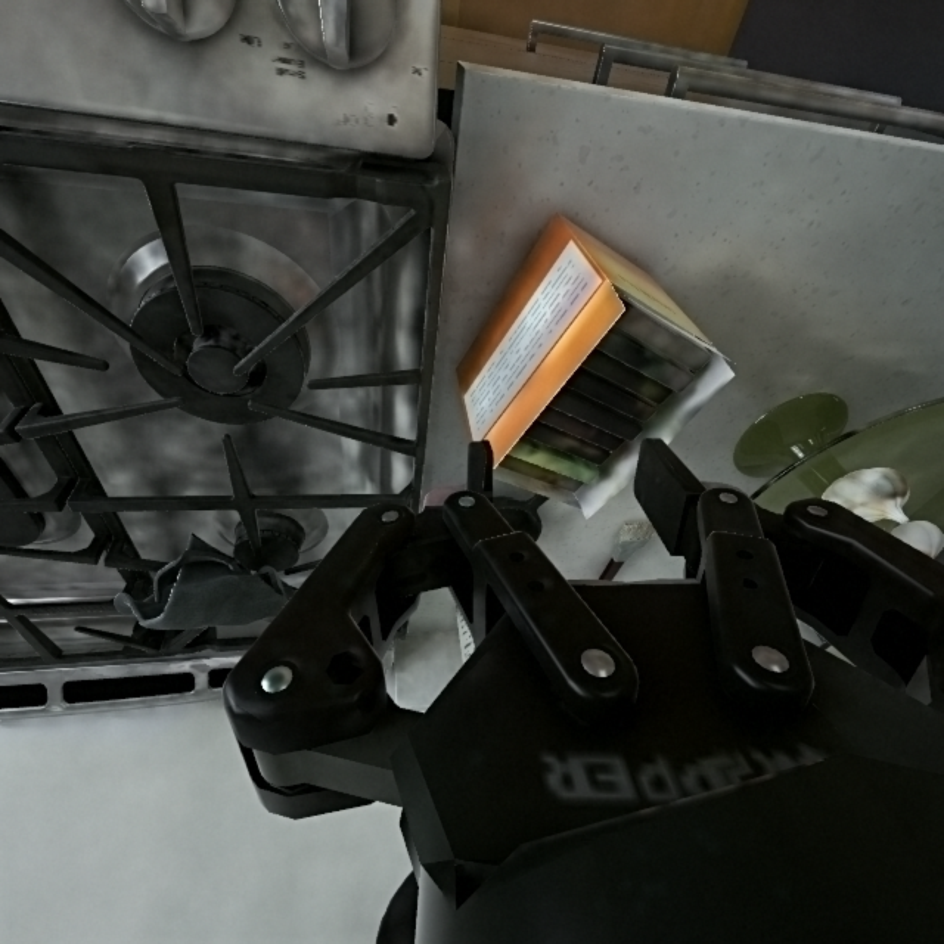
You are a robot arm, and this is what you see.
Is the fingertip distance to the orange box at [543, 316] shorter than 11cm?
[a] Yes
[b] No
b

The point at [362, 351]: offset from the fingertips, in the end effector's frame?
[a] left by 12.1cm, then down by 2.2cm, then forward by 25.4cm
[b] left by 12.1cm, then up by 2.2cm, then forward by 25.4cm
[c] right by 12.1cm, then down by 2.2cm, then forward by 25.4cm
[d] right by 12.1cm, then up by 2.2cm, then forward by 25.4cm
a

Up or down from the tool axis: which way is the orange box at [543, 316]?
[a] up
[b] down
a

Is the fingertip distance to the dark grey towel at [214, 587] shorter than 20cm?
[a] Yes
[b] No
b

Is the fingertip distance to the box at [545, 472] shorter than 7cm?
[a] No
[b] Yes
a

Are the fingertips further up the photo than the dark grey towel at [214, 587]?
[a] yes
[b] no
a

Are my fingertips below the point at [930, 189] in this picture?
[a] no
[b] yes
b

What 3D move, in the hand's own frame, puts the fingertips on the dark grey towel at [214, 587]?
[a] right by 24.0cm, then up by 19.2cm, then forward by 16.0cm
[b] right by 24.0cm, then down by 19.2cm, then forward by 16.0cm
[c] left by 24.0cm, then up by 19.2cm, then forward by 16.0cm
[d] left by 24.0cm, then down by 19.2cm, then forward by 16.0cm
d

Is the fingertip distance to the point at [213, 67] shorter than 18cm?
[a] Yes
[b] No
b

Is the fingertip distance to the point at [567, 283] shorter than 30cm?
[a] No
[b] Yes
b

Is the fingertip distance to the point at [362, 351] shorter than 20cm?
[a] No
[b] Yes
a

